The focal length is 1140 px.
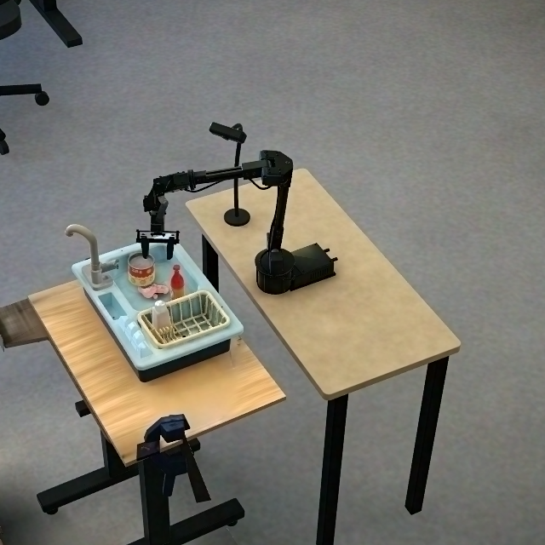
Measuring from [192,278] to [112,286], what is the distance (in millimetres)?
190

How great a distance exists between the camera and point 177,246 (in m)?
2.818

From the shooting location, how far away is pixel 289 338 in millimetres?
2745

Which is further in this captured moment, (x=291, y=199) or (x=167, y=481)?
(x=291, y=199)

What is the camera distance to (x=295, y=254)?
2915mm

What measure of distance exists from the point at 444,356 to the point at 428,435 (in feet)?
1.053

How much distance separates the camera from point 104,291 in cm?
268.8

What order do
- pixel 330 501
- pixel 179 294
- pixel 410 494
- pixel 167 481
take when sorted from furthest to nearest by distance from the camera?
pixel 410 494 → pixel 330 501 → pixel 179 294 → pixel 167 481

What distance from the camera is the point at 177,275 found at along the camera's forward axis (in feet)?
8.820

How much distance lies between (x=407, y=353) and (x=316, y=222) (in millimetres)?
532

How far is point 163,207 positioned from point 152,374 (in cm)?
37.9

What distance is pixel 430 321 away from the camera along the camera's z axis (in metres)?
2.801

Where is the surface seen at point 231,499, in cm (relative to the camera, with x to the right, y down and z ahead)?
(-11.4, 62.4, 313.5)

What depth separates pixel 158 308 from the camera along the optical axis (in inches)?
102.03

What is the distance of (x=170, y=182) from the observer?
2635 millimetres

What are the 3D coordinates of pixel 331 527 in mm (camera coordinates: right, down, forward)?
(157, 675, 3018)

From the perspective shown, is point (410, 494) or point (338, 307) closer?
point (338, 307)

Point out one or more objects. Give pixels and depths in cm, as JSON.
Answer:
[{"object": "can", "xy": [144, 278], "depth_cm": 277.2}, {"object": "blue clamp", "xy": [163, 426], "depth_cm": 239.7}, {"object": "yellow dish rack", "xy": [149, 327], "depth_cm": 264.8}, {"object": "red bottle", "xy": [178, 282], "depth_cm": 269.4}, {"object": "gray faucet spout", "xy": [88, 235], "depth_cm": 260.2}]
